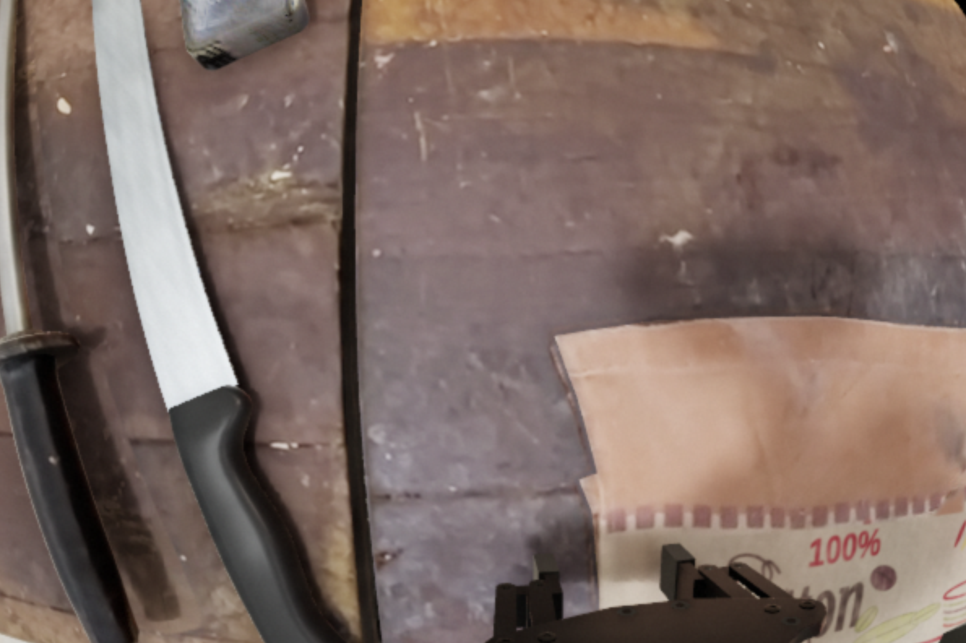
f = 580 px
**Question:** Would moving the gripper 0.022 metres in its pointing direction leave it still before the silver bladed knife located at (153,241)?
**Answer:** No.

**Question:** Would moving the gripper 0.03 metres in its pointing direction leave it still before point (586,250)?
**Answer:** No.

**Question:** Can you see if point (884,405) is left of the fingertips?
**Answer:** No.

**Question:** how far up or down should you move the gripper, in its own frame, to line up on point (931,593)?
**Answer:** Go 43 millimetres down.

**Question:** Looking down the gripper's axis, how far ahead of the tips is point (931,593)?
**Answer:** I'd say 12 millimetres.

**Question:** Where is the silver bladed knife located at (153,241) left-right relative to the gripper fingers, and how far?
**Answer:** 175 millimetres to the left or so.

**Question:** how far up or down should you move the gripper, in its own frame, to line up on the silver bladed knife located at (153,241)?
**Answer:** Shift 122 millimetres up.

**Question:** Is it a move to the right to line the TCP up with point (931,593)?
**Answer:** Yes.

